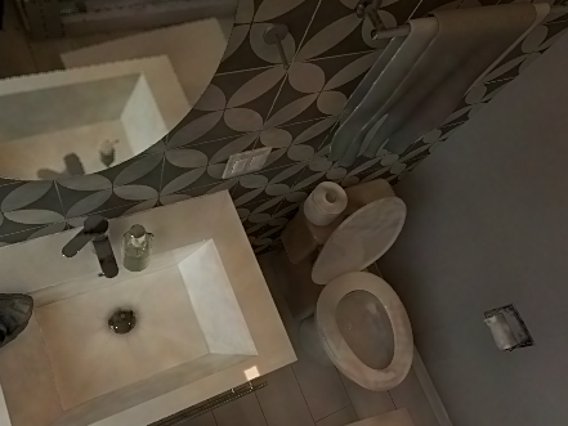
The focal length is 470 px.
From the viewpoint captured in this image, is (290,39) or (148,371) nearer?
(290,39)

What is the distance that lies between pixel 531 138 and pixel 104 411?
54.72 inches

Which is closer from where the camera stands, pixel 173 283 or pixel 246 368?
pixel 246 368

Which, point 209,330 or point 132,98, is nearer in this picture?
point 132,98

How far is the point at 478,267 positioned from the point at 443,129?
527 mm

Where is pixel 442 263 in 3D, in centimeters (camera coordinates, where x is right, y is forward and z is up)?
(63.7, 191.6, -20.5)

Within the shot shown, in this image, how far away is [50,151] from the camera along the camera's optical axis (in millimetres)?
823

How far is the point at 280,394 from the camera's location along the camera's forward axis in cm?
201.2

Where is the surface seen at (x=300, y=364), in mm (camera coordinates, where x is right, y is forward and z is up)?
(74, 2092, -685)

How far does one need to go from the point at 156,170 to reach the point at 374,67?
0.51 metres

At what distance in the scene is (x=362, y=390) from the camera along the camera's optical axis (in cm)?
212.9

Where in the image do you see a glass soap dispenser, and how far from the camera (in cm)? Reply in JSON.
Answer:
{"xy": [135, 243], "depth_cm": 103.9}

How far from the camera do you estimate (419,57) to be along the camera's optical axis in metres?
0.92

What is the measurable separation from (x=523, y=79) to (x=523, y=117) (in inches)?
4.35

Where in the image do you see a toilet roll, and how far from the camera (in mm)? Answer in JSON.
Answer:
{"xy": [322, 211], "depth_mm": 1518}

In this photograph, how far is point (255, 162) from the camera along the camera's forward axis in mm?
1224

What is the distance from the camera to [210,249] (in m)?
1.27

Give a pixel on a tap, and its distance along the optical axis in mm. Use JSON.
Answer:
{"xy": [104, 261], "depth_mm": 1049}

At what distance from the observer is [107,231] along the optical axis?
1045 millimetres

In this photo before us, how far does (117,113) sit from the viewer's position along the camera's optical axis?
2.658ft
